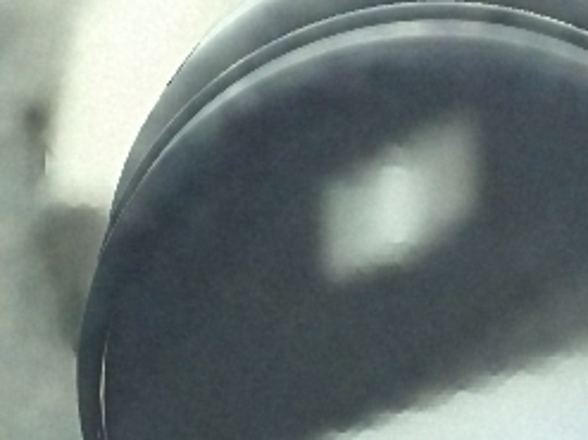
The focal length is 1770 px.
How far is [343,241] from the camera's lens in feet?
0.335

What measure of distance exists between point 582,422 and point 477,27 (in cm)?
2.4

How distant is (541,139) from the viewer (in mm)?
99

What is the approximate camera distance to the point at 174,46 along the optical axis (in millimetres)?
167

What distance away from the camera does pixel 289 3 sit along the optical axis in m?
0.117

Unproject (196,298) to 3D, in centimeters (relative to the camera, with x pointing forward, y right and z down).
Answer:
(10.4, -0.6, 0.5)

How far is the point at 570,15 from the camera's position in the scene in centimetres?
11.4

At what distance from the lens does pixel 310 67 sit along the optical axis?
10.1 cm

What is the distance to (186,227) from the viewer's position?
103 millimetres

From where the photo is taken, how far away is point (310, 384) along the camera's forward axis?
0.344ft

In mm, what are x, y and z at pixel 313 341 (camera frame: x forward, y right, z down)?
(104, 1, 7)

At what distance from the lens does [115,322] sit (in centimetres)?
10.5

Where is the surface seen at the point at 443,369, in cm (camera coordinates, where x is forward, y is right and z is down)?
(10.4, 0.9, 0.9)
